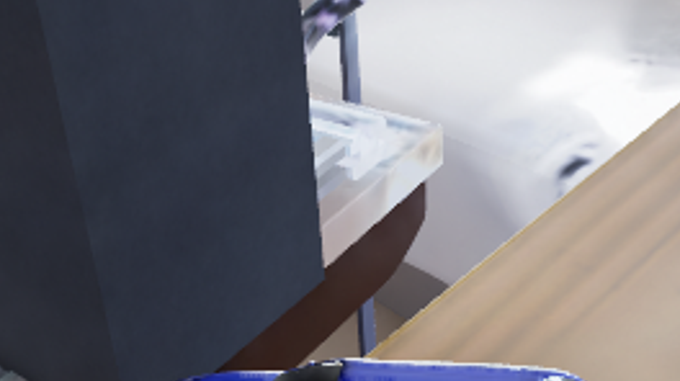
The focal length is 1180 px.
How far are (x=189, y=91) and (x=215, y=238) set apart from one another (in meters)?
0.072

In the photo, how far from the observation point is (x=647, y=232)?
22.3 centimetres

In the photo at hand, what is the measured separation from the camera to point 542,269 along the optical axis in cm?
21.5

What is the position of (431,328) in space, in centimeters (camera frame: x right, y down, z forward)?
(1.5, 2.3, 20.3)

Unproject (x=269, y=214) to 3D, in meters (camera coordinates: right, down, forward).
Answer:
(-0.033, 0.011, 0.542)

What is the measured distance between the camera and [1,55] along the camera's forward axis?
1.393 ft

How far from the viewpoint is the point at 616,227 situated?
0.225 m

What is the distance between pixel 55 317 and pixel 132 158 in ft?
0.285

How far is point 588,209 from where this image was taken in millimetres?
231

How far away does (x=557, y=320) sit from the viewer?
20.2cm

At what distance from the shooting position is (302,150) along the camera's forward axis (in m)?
0.550

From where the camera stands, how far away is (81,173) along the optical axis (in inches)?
17.12

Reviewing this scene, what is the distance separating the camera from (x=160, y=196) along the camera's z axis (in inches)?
18.73

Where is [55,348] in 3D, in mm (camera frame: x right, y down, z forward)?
(-125, 69, 506)
